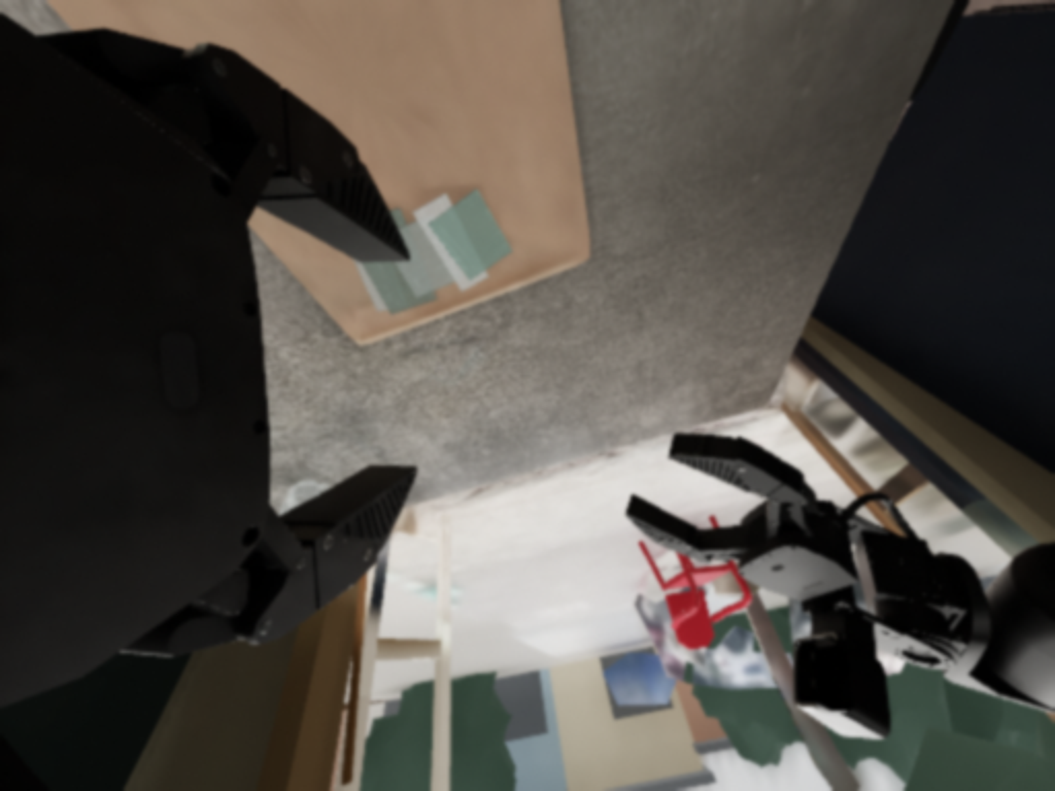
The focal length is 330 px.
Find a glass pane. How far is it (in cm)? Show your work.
Position in the image: (474, 237)
Opposite edges: (449, 251), (494, 219)
Size in pixels = sqrt((494 - 449)^2 + (251 - 219)^2) = 55 px
Real size: about 4.3 cm
Distance from the camera = focal length * real size / size in pixels = 330 * 4.3 / 55 = 25.8 cm
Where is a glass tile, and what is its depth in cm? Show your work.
Position in the image: (427, 277)
Opposite edges: (400, 271), (436, 249)
Size in pixels = sqrt((436 - 400)^2 + (271 - 249)^2) = 42 px
Real size: about 3.4 cm
Distance from the camera = focal length * real size / size in pixels = 330 * 3.4 / 42 = 26.7 cm
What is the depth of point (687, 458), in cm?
26.6
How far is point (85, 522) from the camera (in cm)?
4.4
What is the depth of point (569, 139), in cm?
22.8
